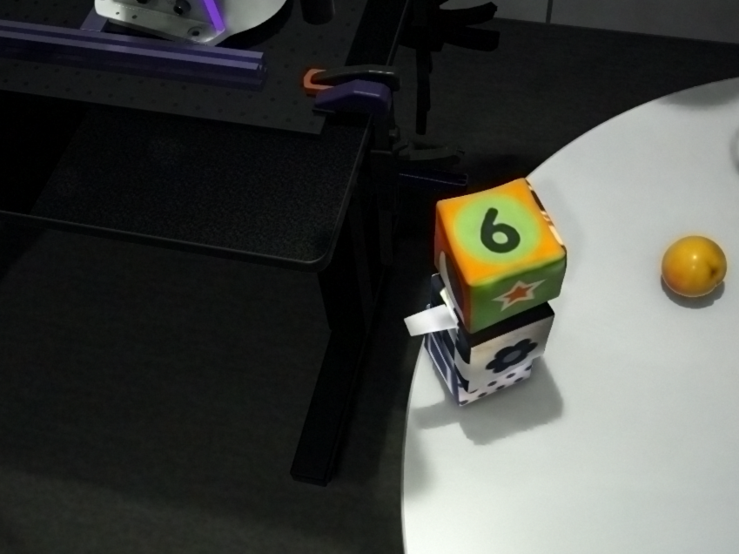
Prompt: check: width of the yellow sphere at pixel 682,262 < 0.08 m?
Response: yes

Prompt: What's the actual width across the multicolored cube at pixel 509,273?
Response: 0.103 m

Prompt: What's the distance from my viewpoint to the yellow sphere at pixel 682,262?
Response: 0.847 m

